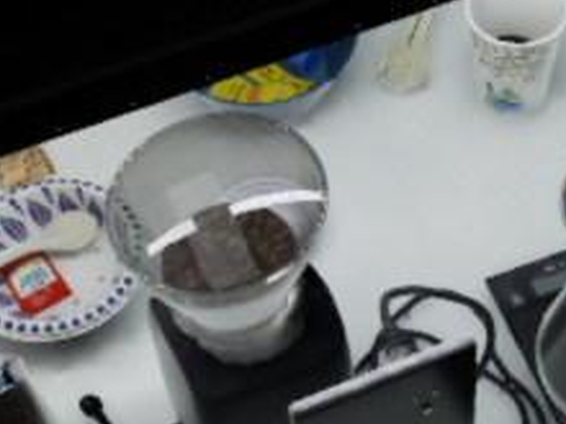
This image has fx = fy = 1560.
Query: Need depth of the black coffee grinder @ [230, 340] from the camera. Measure in centimeters.
Result: 101 cm.
Query: Give me the depth of the grinder hopper @ [261, 191]. Measure in centimeters.
Result: 94 cm.
Query: Say the depth of the spot at [106, 250]. Measure in centimeters.
Result: 132 cm.
Query: Next, the distance between the grinder hopper @ [261, 191] and the black coffee grinder @ [230, 340]. Measure in centimeters.
Result: 12 cm.
Query: distance from the spot at [544, 265] to the spot at [243, 363] (centimeters)?
Result: 36 cm.
